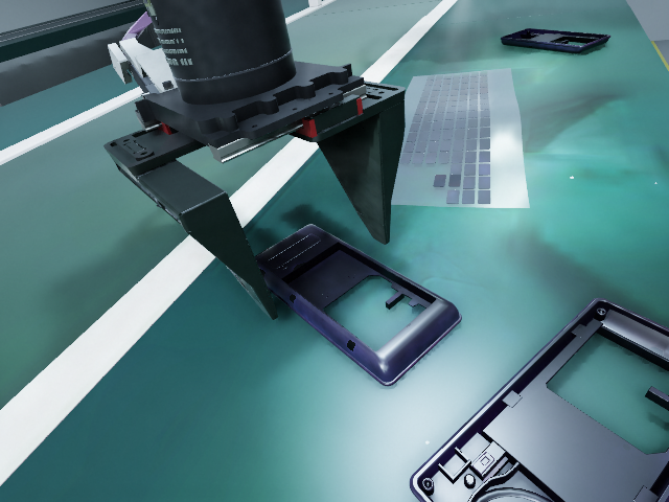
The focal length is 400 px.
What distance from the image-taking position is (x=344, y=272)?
0.783 feet

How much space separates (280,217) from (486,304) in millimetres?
165

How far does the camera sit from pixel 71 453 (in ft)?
0.59

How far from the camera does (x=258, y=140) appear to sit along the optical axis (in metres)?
0.17

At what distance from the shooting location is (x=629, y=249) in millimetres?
224

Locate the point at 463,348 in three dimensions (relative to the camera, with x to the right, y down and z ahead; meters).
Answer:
(0.061, 0.046, 0.190)

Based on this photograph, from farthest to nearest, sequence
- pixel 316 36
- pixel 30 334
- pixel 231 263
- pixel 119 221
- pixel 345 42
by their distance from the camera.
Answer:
pixel 316 36 > pixel 345 42 > pixel 119 221 > pixel 30 334 > pixel 231 263

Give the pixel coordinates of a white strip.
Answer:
(111, 332)

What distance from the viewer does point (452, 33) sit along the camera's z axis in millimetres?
685

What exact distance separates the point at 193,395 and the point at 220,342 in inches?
1.26

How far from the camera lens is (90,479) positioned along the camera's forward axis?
0.17 meters

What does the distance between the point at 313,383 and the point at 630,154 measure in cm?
28.8

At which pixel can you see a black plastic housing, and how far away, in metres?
[303,264], 0.241 metres

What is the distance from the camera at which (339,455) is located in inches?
6.31

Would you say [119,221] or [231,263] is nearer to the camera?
[231,263]

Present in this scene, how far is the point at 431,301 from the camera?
0.680ft

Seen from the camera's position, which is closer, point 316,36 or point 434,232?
point 434,232

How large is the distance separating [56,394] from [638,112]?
0.47 m

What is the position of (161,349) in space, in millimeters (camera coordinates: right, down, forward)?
(-94, 54, 220)
